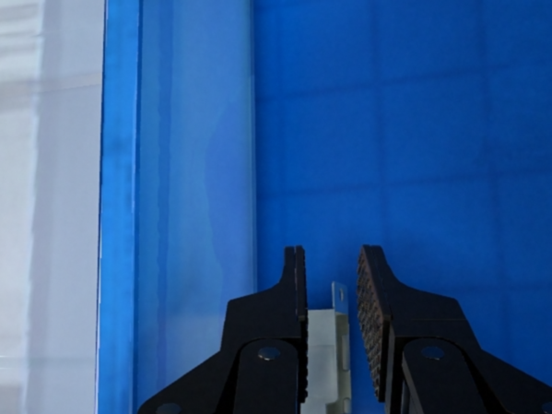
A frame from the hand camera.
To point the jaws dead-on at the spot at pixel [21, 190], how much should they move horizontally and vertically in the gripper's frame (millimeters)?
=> left 111 / down 15
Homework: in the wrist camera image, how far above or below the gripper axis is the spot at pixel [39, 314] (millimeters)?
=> down 52
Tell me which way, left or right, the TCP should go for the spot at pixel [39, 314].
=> left
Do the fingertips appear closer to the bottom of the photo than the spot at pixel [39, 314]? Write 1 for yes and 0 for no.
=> 0
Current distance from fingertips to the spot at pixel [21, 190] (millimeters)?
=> 144
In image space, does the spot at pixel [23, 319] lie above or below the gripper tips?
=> below
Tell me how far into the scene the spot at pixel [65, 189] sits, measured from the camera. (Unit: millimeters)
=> 259
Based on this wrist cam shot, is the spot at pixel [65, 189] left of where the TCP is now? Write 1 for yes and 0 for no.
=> 1
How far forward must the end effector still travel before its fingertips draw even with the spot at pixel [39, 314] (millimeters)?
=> 61
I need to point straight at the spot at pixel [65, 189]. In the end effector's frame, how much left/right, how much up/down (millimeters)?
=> left 92 / down 12
